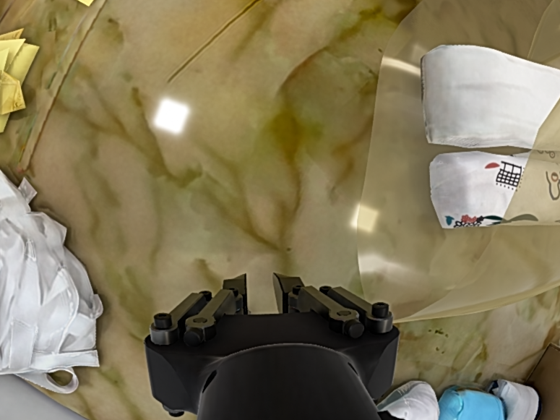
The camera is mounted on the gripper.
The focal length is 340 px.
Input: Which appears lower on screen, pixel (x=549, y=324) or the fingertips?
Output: pixel (x=549, y=324)
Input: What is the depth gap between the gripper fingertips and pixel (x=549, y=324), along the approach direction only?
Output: 60 mm
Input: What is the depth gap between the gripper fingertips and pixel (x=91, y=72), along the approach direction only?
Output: 45 mm
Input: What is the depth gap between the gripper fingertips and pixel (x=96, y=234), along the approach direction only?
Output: 50 mm
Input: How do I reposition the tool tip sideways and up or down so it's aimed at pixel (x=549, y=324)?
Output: right: 383 mm and down: 128 mm
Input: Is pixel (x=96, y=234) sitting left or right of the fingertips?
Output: left
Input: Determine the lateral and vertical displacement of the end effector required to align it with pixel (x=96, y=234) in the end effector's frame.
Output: left: 138 mm and up: 18 mm
